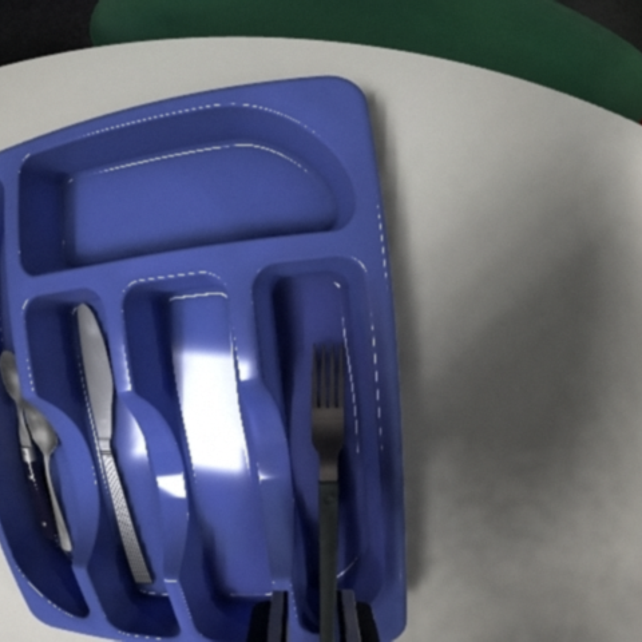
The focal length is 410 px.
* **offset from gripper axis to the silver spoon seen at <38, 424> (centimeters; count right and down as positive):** (-19, -5)
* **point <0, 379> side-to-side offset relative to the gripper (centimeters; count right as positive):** -22
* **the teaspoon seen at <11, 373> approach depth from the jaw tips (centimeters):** 9
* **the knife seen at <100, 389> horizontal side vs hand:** left
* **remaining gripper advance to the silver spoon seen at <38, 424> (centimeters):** 10
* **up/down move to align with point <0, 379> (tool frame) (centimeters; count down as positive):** -8
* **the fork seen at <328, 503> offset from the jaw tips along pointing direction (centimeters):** 8
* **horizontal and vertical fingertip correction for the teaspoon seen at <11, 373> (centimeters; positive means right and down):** (-21, -9)
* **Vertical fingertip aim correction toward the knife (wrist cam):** up
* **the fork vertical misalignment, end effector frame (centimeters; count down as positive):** -2
